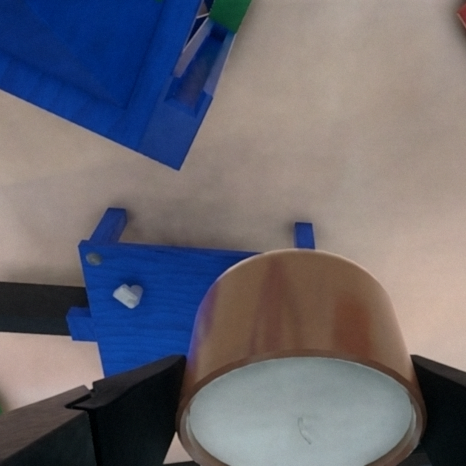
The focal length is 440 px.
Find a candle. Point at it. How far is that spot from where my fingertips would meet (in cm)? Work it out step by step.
Where the fingertips would meet: pixel (296, 367), depth ≈ 12.7 cm
Candle: pixel (303, 373), depth ≈ 9.9 cm
Forward = object depth − fingertip depth = 9.9 − 12.7 = -2.8 cm
Right of the fingertips ≈ 0.0 cm
Down from the fingertips ≈ -0.7 cm
Total distance = √(forward² + right² + down²) = √((-2.8)² + 0.0² + (-0.7)²) = 2.9 cm
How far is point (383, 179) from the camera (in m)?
0.17
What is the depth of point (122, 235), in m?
0.18
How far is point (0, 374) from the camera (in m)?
0.23
